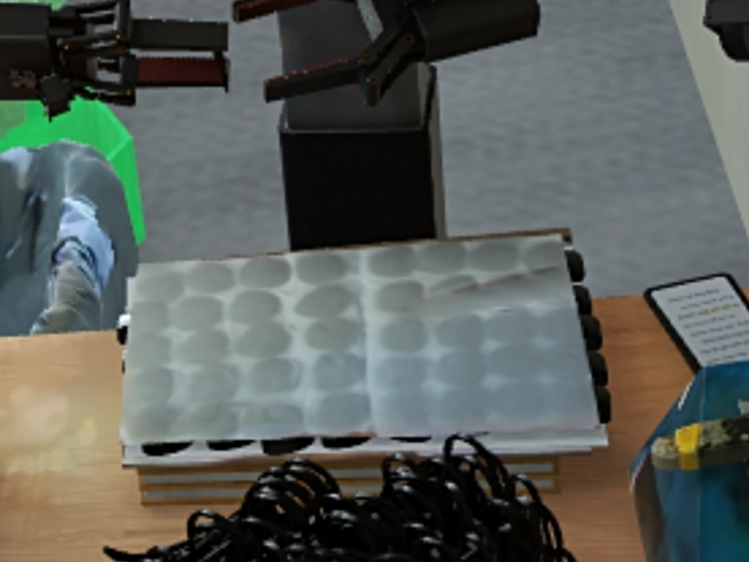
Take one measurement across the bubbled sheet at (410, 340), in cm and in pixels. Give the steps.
Real span ≈ 39.3 cm
Endpoints: (125, 358), (582, 330)
Apparent span = √((582 - 125)² + (358 - 330)²) = 458 px
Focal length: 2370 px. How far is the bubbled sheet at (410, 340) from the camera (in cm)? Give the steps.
Distance from the camera = focal length · real span / apparent span = 2370 · 39.3 / 458 = 203.4 cm
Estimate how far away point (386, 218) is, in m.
2.49
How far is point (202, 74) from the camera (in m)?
1.86
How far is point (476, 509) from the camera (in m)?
1.79
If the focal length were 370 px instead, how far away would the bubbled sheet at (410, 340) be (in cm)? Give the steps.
Distance from the camera = focal length · real span / apparent span = 370 · 39.3 / 458 = 31.7 cm
